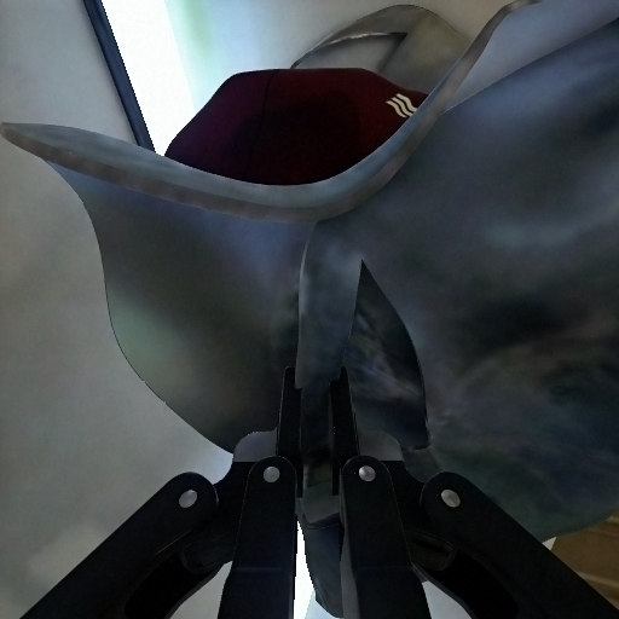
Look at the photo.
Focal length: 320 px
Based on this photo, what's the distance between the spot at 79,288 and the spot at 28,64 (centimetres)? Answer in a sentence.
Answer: The estimated distance from the spot at 28,64 to the spot at 79,288 is 14.0 centimetres.
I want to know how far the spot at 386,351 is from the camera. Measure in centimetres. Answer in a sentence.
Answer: The spot at 386,351 lies at roughly 12.4 centimetres from the camera.
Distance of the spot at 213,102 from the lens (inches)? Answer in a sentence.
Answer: The depth of the spot at 213,102 is 6.9 inches.
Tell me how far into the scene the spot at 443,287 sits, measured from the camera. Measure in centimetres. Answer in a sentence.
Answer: From where the picture was taken, the spot at 443,287 is about 8.3 centimetres away.
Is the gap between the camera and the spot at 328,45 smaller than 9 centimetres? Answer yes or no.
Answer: No
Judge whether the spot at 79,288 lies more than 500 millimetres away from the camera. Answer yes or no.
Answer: No
